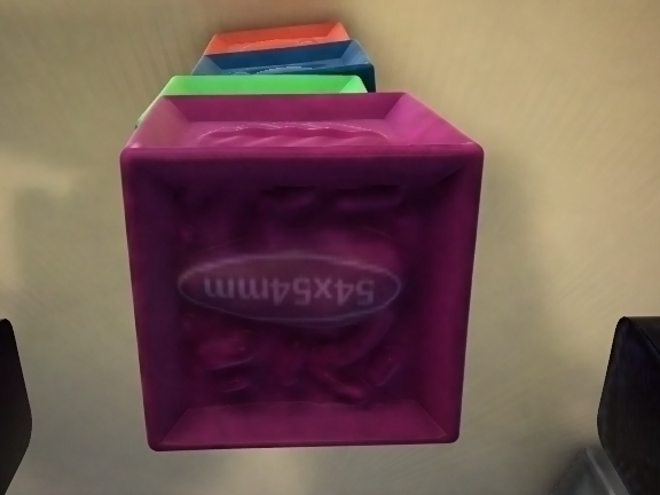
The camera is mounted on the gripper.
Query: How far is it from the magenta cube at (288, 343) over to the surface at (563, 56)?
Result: Roughly 0.246 m.
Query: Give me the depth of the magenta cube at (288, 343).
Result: Roughly 0.124 m from the viewpoint.
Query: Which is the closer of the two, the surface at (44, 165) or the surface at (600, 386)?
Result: The surface at (44, 165) sits closer.
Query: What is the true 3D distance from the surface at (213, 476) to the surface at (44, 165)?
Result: That's roughly 0.193 m.
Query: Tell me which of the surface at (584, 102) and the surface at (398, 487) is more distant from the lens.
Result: The surface at (398, 487) is deeper.
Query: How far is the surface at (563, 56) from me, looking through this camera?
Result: Around 0.323 m.
